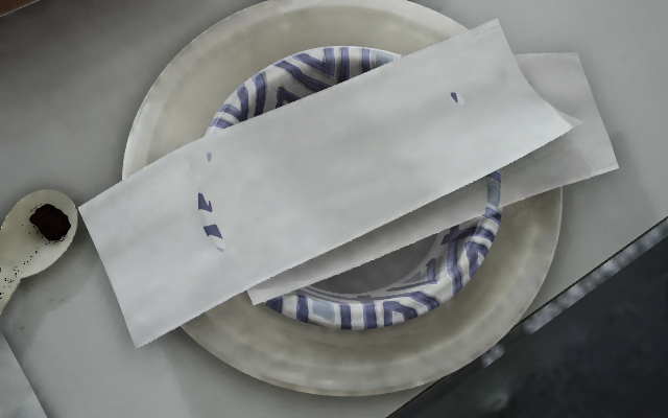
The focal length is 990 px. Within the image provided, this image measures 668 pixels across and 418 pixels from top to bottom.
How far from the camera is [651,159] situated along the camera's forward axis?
1.771 ft

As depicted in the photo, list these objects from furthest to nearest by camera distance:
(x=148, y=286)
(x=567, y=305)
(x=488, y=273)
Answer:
(x=567, y=305), (x=488, y=273), (x=148, y=286)

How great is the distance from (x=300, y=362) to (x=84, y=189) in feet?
0.48

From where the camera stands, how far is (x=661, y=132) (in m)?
0.55

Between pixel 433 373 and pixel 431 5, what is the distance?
21.8 centimetres

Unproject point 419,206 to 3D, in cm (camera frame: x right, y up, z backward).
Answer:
(4.0, 0.1, -47.1)

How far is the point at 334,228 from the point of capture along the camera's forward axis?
0.47 metres

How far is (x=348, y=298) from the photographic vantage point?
1.578 feet

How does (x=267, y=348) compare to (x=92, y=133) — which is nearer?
(x=267, y=348)

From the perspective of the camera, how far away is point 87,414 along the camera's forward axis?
47.3 centimetres

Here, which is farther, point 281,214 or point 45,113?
point 45,113

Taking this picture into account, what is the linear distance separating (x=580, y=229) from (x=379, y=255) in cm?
12.2

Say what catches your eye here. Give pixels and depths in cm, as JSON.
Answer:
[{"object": "spoon", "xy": [31, 217], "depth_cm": 50.0}, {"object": "white folded napkin", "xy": [284, 156], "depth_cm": 48.3}]

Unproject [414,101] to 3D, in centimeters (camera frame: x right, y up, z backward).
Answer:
(4.1, 5.4, -49.9)

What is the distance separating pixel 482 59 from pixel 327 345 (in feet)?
0.54

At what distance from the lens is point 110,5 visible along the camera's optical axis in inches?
21.88

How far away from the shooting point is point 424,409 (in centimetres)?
58.3

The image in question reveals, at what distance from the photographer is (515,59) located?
20.54 inches
